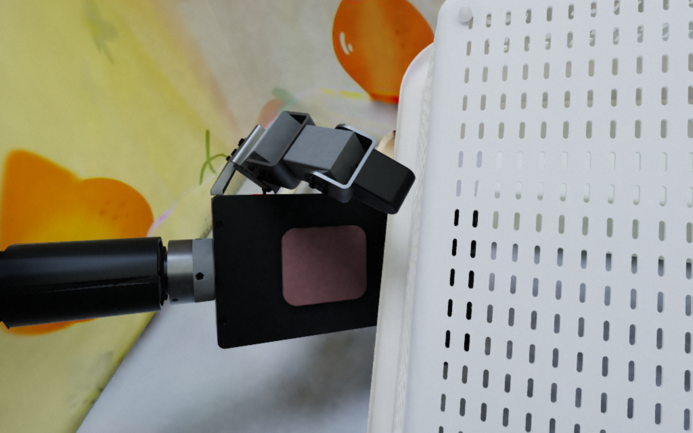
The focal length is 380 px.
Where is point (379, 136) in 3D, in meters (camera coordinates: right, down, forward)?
(0.057, -0.135, 0.642)

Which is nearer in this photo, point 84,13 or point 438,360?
point 438,360

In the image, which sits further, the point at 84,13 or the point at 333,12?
the point at 333,12

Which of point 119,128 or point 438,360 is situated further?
point 119,128

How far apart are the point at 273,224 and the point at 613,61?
1.365 feet

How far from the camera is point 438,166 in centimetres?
15.9

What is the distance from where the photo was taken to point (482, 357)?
0.473 feet

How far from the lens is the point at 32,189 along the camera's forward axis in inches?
13.71

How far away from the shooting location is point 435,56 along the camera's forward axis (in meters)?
0.169

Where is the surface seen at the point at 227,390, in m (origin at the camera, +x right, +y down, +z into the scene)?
(-0.131, 0.191, 0.418)

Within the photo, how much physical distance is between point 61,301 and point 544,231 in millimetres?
259

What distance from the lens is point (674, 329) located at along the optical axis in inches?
4.95

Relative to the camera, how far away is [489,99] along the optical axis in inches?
6.12

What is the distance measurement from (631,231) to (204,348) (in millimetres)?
453

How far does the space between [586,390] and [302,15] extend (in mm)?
550

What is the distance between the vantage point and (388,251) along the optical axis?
26.6cm

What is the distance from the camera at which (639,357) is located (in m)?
0.128

